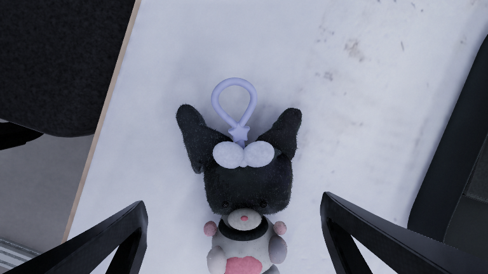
The TCP reaches the plush toy at <239, 248> after a tool-frame translation of 0.2 centimetres right, 4.8 centimetres down and 1.3 centimetres forward.
The horizontal offset in the image from the tool tip to the surface at <487, 227> is 23.6 centimetres right.
In the wrist camera view, aligning the jaws with the surface at <461, 233> takes a move of 21.1 centimetres right and 8.3 centimetres down.
